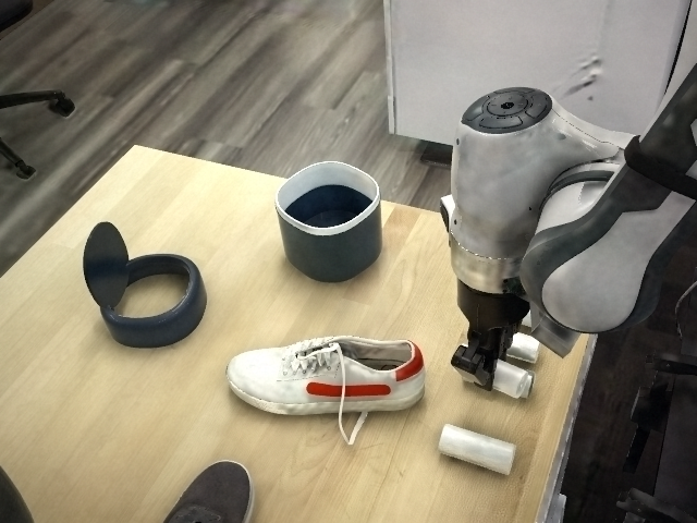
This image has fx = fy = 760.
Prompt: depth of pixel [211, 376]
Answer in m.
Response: ~0.959 m.

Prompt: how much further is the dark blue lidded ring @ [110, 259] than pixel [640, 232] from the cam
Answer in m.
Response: ~0.504 m.

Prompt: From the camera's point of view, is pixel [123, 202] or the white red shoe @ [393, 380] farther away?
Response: Pixel [123, 202].

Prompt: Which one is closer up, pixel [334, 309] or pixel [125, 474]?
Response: Pixel [125, 474].

